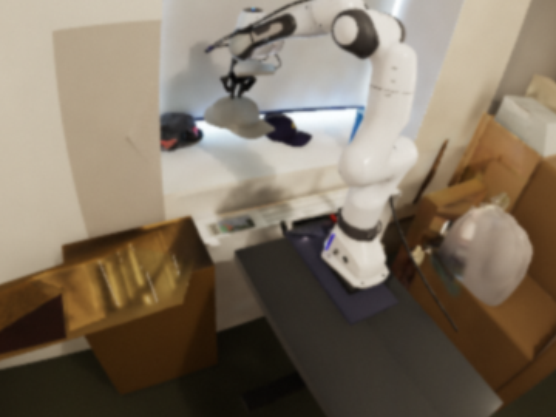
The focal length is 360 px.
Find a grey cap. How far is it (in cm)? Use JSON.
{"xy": [226, 111], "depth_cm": 123.2}
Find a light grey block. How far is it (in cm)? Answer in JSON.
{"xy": [530, 122], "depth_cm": 172.8}
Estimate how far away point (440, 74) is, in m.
1.552
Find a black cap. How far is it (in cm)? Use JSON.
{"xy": [283, 132], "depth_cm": 159.9}
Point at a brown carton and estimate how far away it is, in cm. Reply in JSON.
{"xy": [136, 340], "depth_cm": 115.2}
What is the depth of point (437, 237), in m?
1.910
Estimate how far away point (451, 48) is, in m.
1.474
